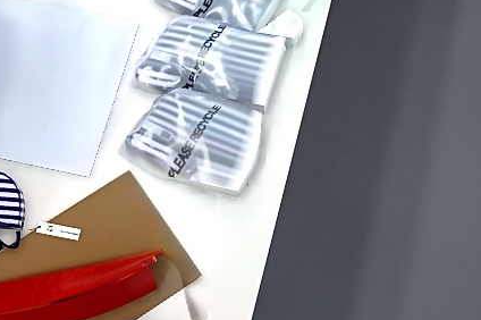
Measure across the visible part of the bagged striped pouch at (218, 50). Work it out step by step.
True size ≈ 35.5 cm
Edges: (152, 39), (281, 62)
Apparent size = sqrt((281 - 152)^2 + (62 - 39)^2) = 131 px
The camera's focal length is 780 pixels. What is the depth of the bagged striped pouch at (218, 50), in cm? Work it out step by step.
Depth = focal length * true size / apparent size = 780 * 35.5 / 131 = 211.4 cm
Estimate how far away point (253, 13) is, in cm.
213.2
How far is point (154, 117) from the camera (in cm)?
202.0
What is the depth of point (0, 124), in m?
2.089
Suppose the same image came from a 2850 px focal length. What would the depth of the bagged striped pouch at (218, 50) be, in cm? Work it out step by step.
Depth = focal length * true size / apparent size = 2850 * 35.5 / 131 = 772.3 cm
